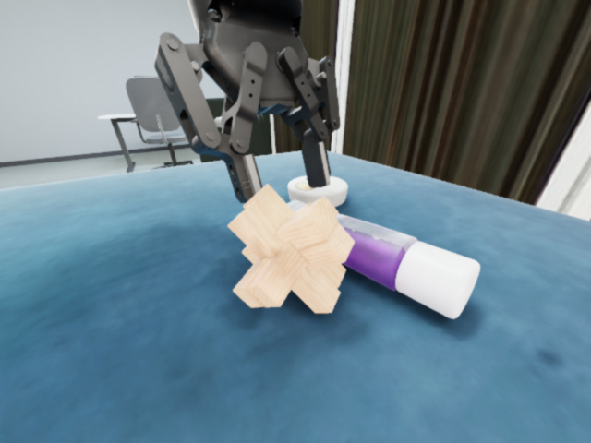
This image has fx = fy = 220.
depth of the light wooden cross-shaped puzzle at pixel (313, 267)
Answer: about 11.4 cm
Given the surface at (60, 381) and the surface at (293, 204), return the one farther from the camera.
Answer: the surface at (293, 204)
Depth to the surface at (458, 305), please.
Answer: about 10.6 cm
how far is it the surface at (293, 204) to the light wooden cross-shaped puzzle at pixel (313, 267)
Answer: about 12.5 cm
